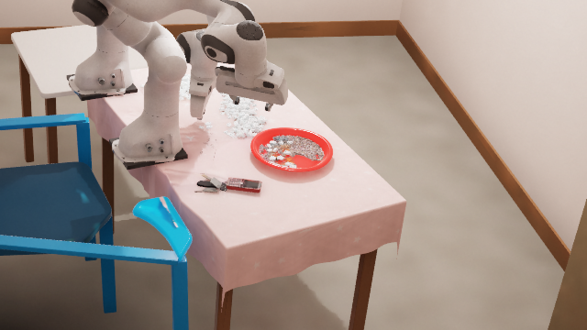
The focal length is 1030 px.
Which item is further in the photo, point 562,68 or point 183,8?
point 562,68

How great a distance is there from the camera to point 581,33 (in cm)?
385.6

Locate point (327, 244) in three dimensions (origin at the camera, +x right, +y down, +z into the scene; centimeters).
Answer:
(10.4, 24.0, 312.7)

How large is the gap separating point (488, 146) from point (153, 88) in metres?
2.014

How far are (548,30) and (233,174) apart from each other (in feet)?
5.195

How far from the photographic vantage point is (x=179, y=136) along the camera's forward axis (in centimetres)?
328.9

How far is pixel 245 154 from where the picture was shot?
3342 millimetres

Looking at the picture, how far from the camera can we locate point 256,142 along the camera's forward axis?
3.361 m

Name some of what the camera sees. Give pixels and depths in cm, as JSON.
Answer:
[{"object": "red mobile phone", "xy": [257, 186], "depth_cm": 316.4}, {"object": "red plastic bowl", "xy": [304, 167], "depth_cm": 330.3}]

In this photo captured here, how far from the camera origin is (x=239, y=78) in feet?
9.089

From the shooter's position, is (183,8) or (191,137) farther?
(191,137)

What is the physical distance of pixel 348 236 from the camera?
10.332ft

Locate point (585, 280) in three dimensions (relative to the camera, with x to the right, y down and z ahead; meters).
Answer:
(0.869, 0.345, 3.070)

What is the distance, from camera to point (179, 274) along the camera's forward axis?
297.4 cm

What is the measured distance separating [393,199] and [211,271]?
2.002 ft

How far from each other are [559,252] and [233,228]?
1.647 metres

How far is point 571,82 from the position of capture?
3946 millimetres

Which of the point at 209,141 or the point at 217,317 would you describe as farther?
the point at 209,141
